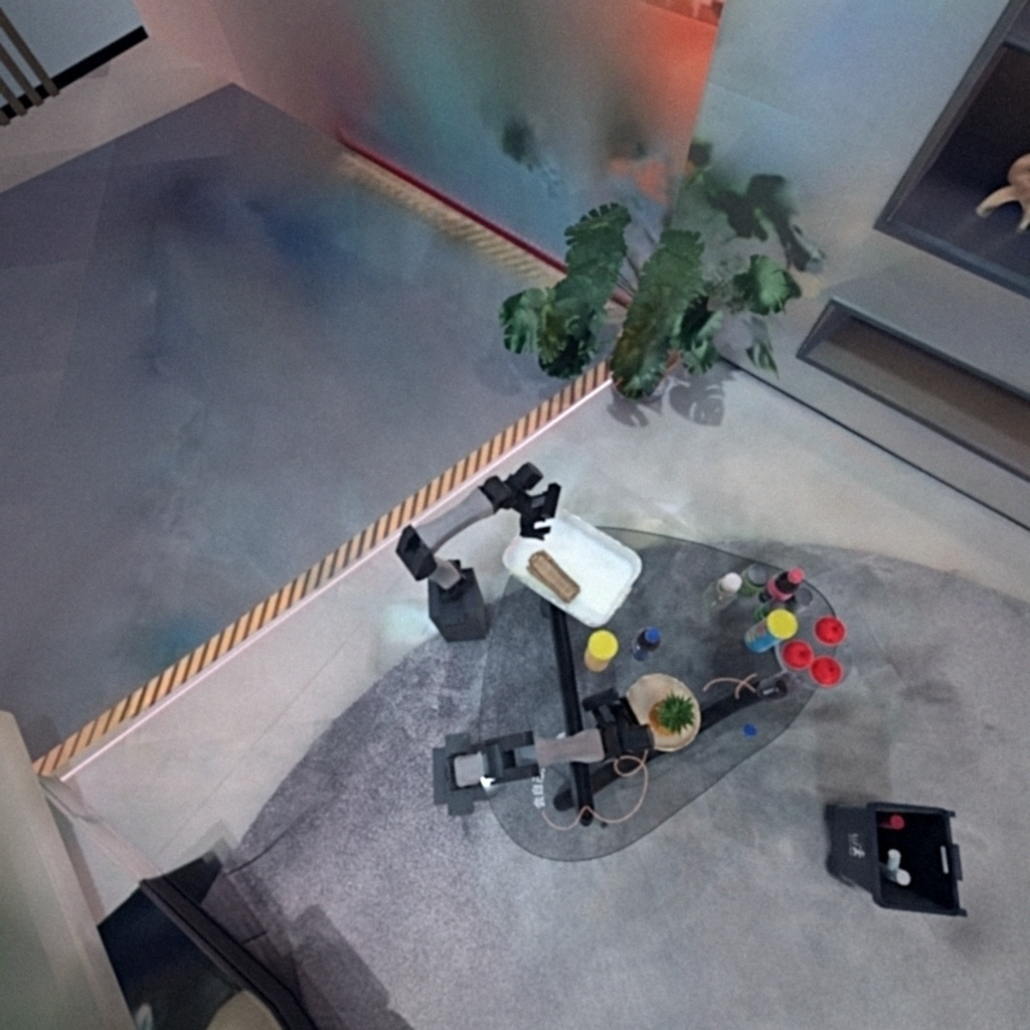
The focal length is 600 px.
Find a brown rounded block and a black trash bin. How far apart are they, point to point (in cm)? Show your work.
Brown rounded block: at (554, 575), depth ≈ 175.4 cm
Black trash bin: at (866, 840), depth ≈ 159.9 cm
Gap across the image ≈ 106.6 cm
Depth gap = 175.4 - 159.9 = 15.5 cm
Straight-line distance = √(gap across the image² + depth gap²) = √(106.6² + 15.5²) = 107.7 cm
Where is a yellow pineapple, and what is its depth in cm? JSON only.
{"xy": [672, 716], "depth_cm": 145.1}
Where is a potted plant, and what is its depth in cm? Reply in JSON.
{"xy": [642, 368], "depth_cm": 188.3}
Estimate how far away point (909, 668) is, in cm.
202.7
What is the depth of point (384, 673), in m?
2.073
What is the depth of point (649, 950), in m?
1.733
